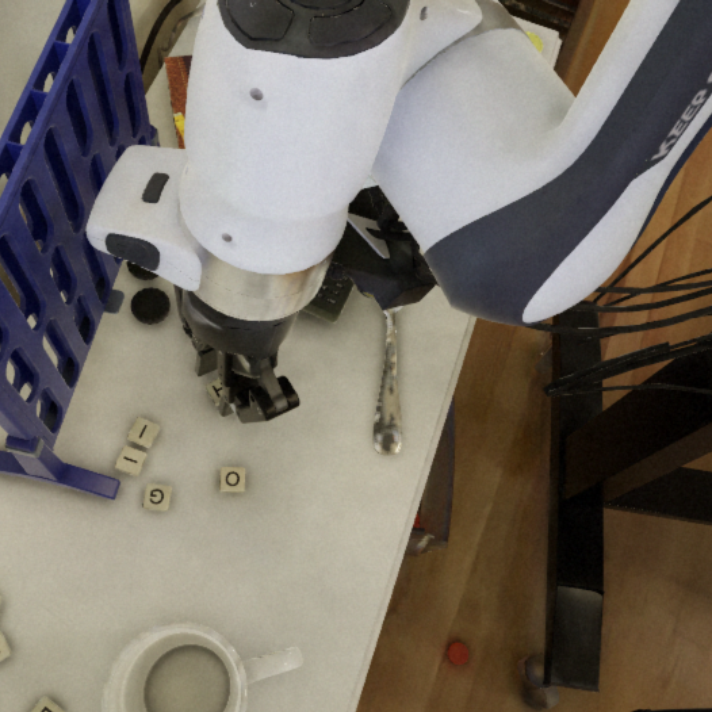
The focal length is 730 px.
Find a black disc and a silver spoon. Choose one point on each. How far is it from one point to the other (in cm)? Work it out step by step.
Black disc: at (150, 301), depth ≈ 60.7 cm
Silver spoon: at (383, 446), depth ≈ 58.2 cm
Gap in the image plane ≈ 22.6 cm
Depth gap = 60.7 - 58.2 = 2.5 cm
Distance = sqrt(gap in the image plane^2 + depth gap^2) = sqrt(22.6^2 + 2.5^2) = 22.7 cm
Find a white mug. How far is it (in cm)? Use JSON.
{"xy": [180, 697], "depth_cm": 50.2}
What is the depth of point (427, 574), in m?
1.169
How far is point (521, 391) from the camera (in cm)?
129.9
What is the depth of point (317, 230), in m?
0.346
